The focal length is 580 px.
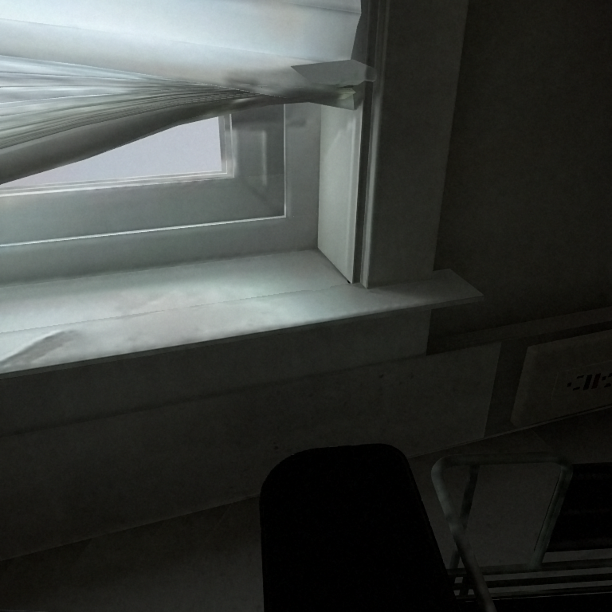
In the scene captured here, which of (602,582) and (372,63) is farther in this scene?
(602,582)

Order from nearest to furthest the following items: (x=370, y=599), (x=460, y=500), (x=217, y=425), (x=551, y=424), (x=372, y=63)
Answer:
1. (x=370, y=599)
2. (x=372, y=63)
3. (x=217, y=425)
4. (x=460, y=500)
5. (x=551, y=424)

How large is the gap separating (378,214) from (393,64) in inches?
3.62

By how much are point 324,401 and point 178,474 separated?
121 millimetres

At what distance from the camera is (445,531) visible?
434mm

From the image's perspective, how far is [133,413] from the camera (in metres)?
0.390

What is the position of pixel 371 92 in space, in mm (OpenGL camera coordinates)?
(40, 130, -352)

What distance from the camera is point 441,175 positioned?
383 millimetres

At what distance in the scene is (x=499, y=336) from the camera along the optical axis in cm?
48.3

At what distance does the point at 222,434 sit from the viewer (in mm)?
423

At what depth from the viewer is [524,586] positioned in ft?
1.295

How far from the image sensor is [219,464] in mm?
435

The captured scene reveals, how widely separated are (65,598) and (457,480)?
30.4 centimetres

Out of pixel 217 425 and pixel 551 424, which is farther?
pixel 551 424

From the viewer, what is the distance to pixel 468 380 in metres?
0.484

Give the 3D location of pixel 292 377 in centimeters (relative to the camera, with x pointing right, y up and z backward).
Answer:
(-1.0, -5.2, -42.1)

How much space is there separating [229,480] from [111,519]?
3.51 inches
